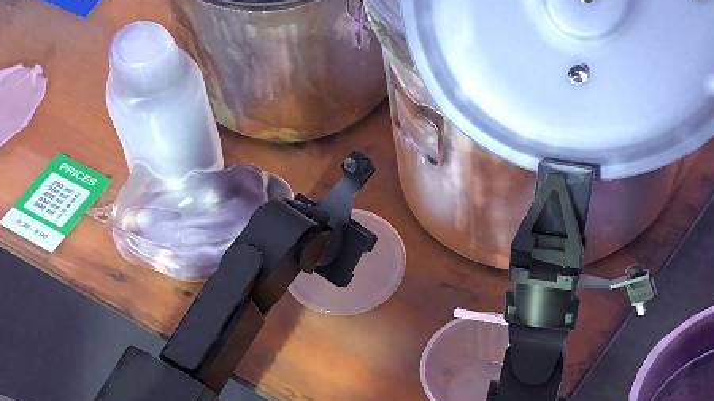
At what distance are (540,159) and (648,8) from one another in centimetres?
17.6

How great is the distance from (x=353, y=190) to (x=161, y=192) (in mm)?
281

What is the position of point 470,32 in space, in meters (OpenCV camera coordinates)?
(0.106, -0.157, 2.088)

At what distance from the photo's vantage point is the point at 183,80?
2496 millimetres

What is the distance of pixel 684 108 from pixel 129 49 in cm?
68.1

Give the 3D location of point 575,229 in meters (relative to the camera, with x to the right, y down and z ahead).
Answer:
(0.204, 0.027, 2.092)

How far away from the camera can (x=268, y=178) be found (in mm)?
2552

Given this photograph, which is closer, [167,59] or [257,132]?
[167,59]

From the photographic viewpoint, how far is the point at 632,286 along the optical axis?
2.112 metres

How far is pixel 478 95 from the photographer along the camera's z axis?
209.8 centimetres

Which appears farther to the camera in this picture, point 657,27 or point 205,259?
point 205,259

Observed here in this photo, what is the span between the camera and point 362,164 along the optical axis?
2.403 m

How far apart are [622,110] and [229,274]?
0.471 meters

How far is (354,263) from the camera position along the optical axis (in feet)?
7.898

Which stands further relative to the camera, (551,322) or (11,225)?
(11,225)

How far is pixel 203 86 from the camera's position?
2.522 m

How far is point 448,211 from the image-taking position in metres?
2.484
